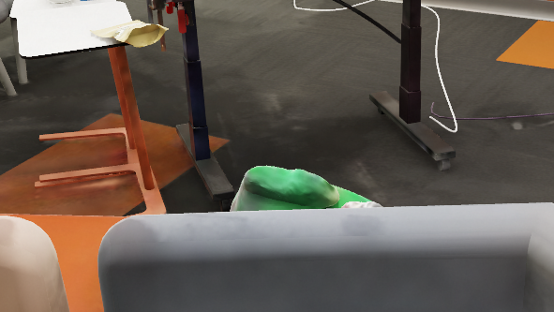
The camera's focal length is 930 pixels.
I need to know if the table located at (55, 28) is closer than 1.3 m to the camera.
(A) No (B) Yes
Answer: A
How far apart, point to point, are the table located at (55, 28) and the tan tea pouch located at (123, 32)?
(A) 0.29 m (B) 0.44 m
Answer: A
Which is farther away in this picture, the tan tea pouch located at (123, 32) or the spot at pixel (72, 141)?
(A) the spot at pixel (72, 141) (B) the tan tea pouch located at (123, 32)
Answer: A
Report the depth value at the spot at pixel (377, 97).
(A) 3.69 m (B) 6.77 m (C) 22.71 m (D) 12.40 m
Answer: A
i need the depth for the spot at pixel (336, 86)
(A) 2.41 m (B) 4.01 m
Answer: B
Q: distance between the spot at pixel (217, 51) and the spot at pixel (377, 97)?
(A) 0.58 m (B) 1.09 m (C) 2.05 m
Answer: B
